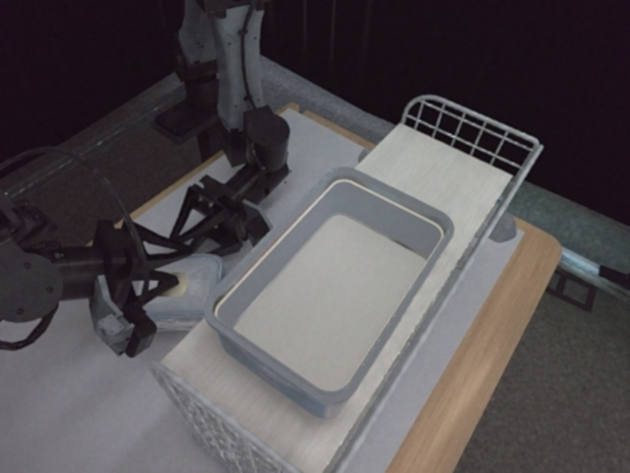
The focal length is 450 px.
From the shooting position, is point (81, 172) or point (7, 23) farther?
point (81, 172)

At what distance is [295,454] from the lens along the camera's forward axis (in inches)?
12.32

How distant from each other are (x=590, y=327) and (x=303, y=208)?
1231 millimetres

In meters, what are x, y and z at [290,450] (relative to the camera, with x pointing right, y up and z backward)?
(-0.017, -0.151, -0.314)

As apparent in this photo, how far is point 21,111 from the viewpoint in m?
1.468

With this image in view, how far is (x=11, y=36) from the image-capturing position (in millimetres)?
1357

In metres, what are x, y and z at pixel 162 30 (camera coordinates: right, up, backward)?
(-0.585, 0.794, -1.713)

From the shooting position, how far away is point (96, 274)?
1.518ft

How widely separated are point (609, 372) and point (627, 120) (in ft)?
2.313

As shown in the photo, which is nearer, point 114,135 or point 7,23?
point 7,23

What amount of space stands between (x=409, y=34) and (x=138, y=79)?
105.5 cm

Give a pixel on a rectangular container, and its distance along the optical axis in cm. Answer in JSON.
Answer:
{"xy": [325, 282], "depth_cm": 40.0}

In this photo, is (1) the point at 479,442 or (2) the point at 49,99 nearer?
(1) the point at 479,442

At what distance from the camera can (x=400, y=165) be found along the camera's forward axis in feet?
1.645

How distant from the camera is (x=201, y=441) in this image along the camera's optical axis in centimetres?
49.8

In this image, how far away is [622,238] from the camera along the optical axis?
4.885 ft

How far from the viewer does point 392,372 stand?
0.555 m

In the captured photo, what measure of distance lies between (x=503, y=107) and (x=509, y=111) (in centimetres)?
3.2
